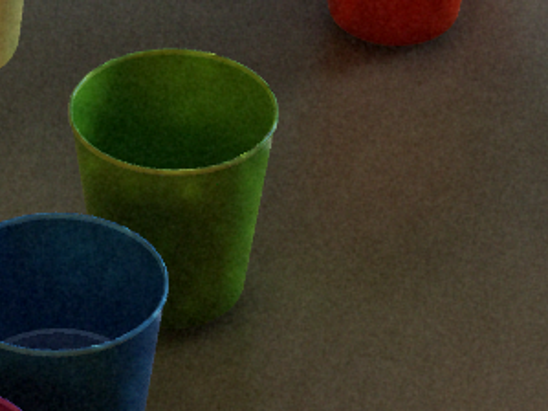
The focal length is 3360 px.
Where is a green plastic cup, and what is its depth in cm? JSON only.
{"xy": [189, 186], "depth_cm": 118.7}
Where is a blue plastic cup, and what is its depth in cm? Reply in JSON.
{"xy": [41, 322], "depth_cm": 118.4}
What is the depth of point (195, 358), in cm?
123.2
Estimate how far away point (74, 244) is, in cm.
116.7
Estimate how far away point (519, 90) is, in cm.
136.6
